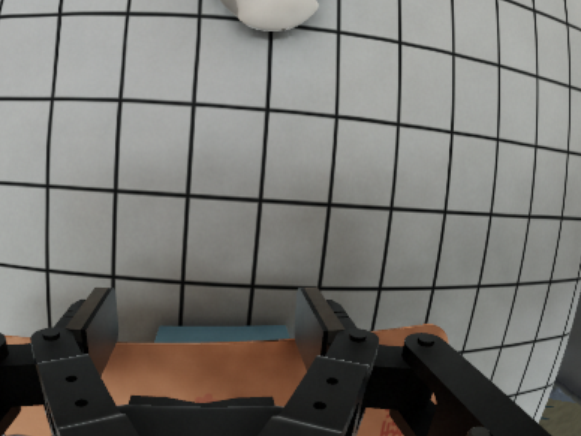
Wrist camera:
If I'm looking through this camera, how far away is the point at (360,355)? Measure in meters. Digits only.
0.101

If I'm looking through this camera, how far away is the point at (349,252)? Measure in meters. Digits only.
0.235

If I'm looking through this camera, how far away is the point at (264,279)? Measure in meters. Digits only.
0.227

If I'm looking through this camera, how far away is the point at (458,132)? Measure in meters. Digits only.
0.239

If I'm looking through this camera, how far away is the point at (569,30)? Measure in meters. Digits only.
0.248

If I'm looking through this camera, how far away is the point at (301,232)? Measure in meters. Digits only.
0.227

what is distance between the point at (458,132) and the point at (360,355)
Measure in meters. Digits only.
0.183

